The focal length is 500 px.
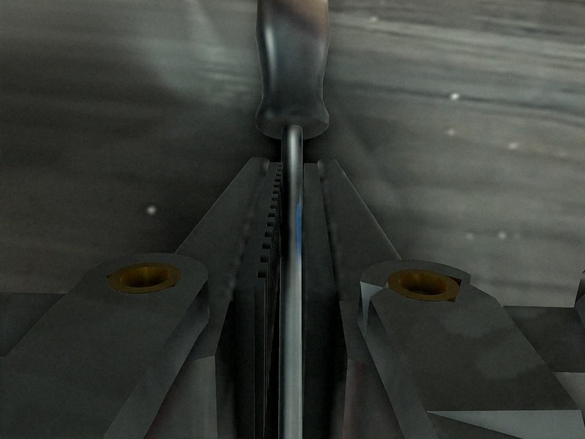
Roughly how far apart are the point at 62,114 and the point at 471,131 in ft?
0.366

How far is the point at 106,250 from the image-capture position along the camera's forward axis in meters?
0.128

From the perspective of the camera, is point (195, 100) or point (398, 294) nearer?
point (398, 294)

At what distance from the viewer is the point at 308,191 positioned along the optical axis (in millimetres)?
89

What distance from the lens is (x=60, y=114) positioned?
0.136 metres

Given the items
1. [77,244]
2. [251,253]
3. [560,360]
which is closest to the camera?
[560,360]

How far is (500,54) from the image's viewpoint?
141 millimetres

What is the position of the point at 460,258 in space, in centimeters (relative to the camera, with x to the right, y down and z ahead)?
(4.3, 1.0, 12.8)

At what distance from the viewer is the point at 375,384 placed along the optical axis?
0.039m

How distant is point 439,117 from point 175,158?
0.073 meters

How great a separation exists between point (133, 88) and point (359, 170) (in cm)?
6.6

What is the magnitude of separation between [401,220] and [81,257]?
0.083 meters

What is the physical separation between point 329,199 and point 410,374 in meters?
0.053

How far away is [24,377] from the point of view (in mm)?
29

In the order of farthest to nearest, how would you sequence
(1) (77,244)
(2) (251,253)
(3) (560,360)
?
(1) (77,244), (2) (251,253), (3) (560,360)

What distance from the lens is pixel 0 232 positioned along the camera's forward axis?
0.423ft

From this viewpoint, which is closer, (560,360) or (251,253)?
(560,360)

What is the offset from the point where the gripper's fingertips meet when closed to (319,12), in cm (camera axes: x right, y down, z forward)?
(0.7, -4.7, 0.6)

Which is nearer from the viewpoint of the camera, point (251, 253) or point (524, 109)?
point (251, 253)

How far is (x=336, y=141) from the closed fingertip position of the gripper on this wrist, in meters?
0.031

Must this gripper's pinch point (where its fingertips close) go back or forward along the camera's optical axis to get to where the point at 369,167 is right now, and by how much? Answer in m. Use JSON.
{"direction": "forward", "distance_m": 0.020}

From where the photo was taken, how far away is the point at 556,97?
13.8cm

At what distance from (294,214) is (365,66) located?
0.175ft

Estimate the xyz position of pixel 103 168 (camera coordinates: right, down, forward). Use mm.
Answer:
(-50, -13, 133)

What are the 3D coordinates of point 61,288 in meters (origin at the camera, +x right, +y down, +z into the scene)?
(-0.058, 0.018, 0.126)

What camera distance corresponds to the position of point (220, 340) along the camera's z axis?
0.140ft

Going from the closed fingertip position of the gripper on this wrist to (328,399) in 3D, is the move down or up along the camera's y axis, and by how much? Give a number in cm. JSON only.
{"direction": "down", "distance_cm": 2.3}
